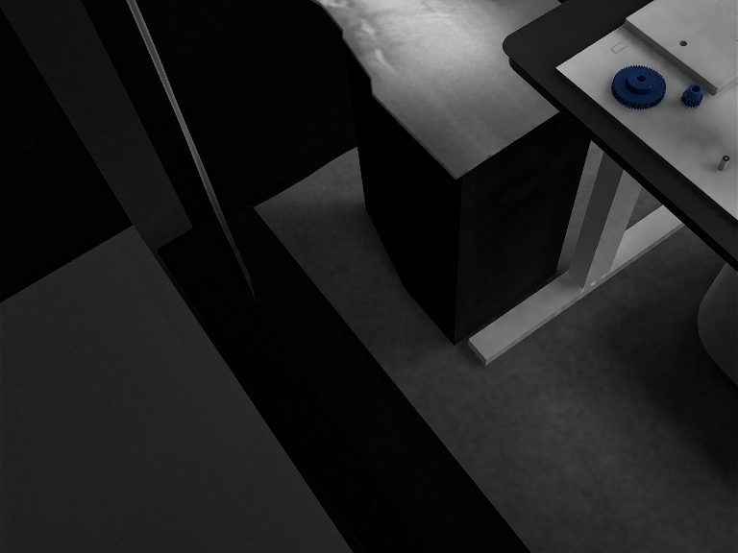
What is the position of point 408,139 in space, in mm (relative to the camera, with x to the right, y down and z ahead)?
(66, -227, 1327)

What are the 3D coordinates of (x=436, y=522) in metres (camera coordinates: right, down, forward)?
(0.134, 0.486, 1.581)

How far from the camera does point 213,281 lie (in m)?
1.885

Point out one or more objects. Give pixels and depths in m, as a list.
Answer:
- large blue gear [633,93]: 0.950 m

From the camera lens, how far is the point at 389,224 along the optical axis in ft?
5.693

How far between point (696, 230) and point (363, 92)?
754 mm

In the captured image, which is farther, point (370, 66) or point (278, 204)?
point (278, 204)

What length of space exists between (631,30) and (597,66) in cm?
7.3

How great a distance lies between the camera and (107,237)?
1.983 meters

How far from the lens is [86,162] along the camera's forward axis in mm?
1767

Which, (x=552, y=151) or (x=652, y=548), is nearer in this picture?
(x=552, y=151)

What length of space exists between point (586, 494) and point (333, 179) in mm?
962

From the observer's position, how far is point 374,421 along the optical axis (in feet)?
5.546

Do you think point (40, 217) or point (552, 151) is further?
point (40, 217)

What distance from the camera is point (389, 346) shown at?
1.794 meters

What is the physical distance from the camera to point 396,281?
187.3 cm

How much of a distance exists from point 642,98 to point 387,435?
0.951 meters

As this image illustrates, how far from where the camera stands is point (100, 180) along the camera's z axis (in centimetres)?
183.2
